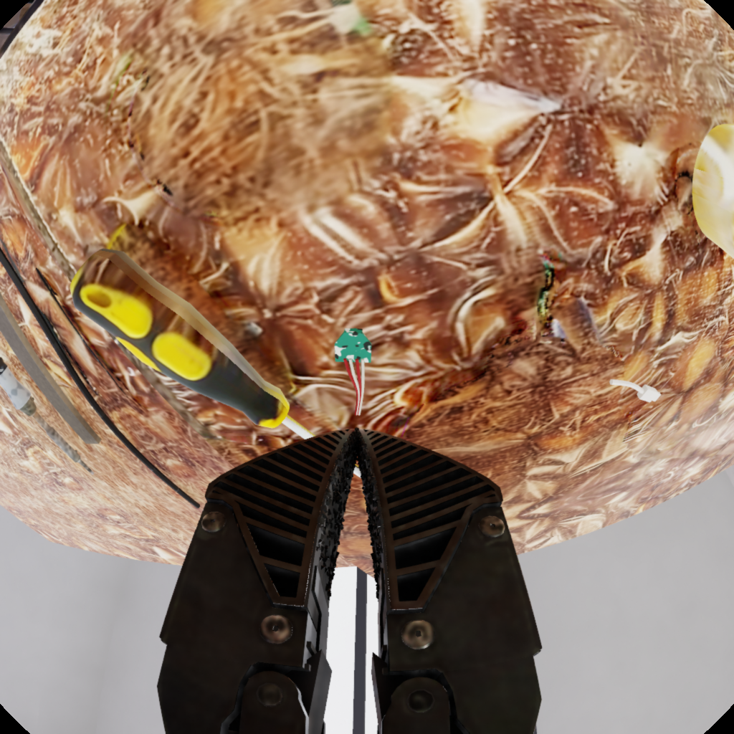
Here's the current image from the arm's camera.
Quick one: depth of the small green circuit board at [355, 348], in cm? A rough figure will do. Format: JSON
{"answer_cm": 14}

The soldering iron at [25, 403] nearer to the lens than the grey flat metal file at [18, 341]? Format: JSON
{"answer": false}

Out of pixel [77, 292] and pixel [470, 489], which one is the farther away? Format: JSON
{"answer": "pixel [77, 292]"}

At what distance from the camera does pixel [362, 383] appear, in cm? A rough figure will do. Format: JSON
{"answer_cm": 15}

which is nearer, the black cord at [84, 391] or pixel [115, 287]
Format: JSON
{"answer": "pixel [115, 287]"}

